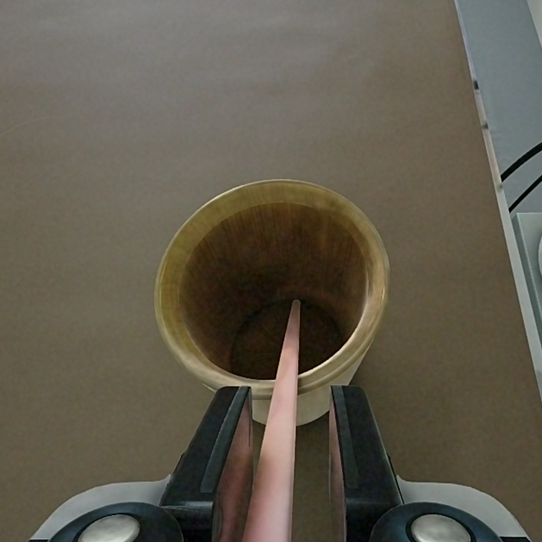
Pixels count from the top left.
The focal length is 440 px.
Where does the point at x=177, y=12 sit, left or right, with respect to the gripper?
Confirmed: left.

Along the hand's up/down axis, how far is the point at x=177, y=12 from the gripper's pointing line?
Moving 23.5 centimeters up aligns it.

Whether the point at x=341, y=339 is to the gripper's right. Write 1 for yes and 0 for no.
1

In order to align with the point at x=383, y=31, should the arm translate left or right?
Right, as far as I can tell.

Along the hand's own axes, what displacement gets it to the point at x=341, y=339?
The gripper should go 2.5 centimeters right, 2.6 centimeters down and 17.2 centimeters forward.

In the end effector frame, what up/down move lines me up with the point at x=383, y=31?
Roughly 21.3 centimeters up.

